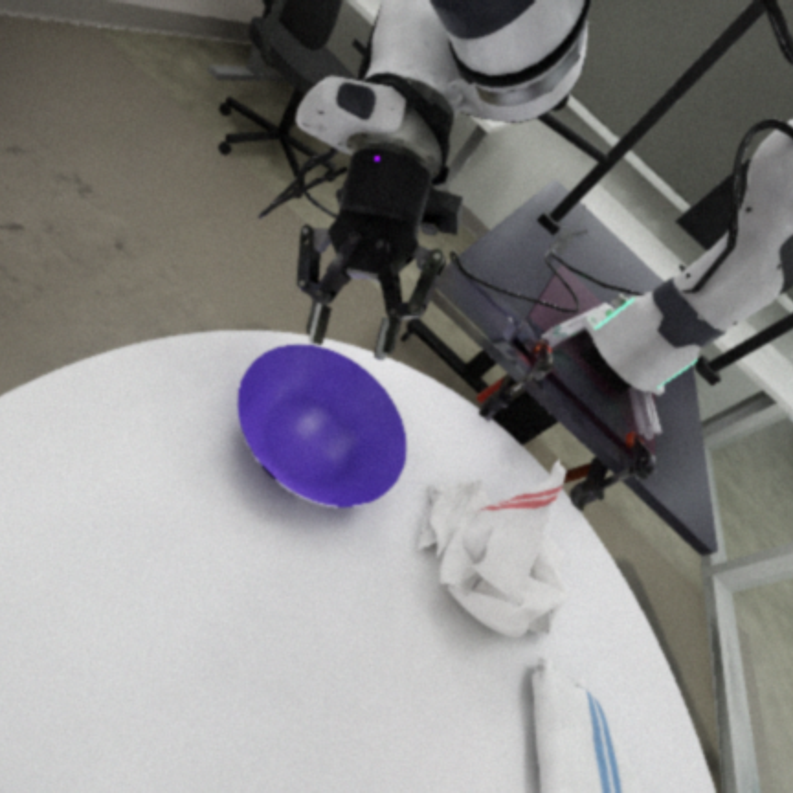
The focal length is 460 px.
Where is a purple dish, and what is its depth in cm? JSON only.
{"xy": [358, 452], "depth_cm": 54.9}
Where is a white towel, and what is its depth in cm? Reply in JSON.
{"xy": [597, 755], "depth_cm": 46.5}
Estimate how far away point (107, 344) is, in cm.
129.1
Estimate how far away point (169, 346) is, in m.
0.505
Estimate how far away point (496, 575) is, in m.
0.446
